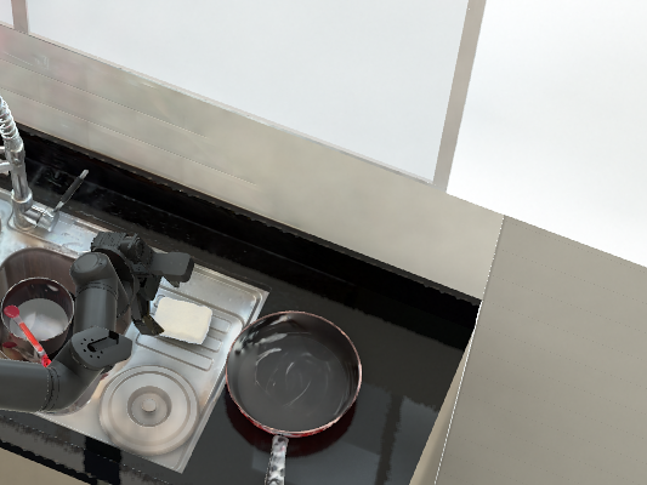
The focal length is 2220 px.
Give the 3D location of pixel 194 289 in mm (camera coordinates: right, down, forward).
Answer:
(-252, 91, 4345)

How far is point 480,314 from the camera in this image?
4281 millimetres

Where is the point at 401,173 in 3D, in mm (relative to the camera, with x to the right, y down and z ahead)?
(139, -123, 3989)

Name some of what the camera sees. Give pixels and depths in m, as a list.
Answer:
- pot lid (141, 424): 4.185 m
- frying pan (284, 382): 4.226 m

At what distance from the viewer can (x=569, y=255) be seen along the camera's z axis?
13.064ft

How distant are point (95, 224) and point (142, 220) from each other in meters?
0.10

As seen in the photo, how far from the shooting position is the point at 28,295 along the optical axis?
4398mm

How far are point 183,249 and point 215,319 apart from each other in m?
0.16

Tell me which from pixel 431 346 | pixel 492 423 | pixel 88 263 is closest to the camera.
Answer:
pixel 88 263

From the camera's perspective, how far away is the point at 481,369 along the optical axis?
14.631 feet

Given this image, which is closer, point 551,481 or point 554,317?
point 554,317

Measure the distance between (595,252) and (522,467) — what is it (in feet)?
3.06

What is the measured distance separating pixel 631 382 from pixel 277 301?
70.0 cm

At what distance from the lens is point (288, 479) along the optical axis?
13.551 feet

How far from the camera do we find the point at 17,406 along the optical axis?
370.0 cm

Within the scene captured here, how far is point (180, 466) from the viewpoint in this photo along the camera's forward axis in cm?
415.1

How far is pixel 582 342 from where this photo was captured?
4.22m

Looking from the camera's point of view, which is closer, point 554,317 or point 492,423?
point 554,317
